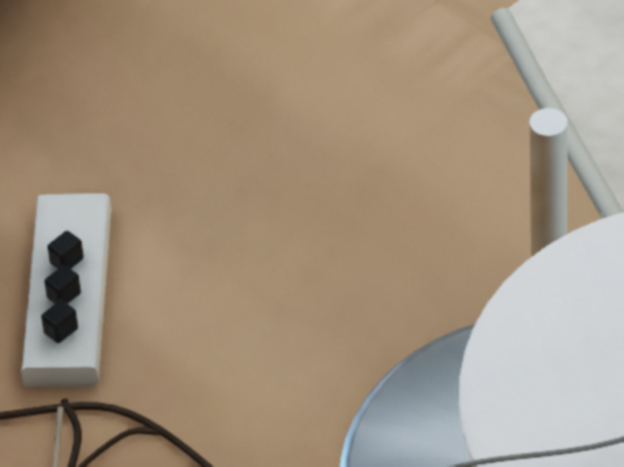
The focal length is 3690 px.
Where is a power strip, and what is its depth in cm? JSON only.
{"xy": [68, 277], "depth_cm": 366.5}
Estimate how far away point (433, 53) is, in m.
3.909
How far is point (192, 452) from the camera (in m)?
3.567
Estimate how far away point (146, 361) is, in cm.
366.1
